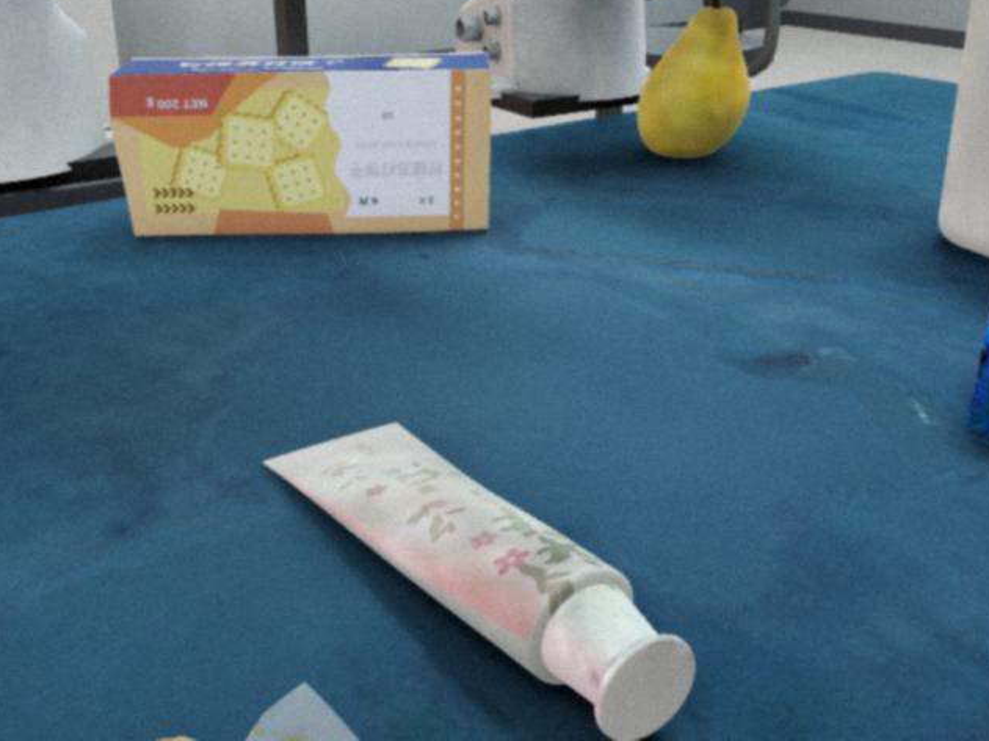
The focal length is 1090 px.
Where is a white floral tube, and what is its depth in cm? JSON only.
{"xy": [392, 467], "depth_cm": 36.0}
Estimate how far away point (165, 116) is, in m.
0.590
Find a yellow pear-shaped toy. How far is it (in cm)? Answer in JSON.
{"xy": [701, 96], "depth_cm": 74.9}
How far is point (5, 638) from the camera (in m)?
0.300
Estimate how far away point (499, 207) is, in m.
0.675
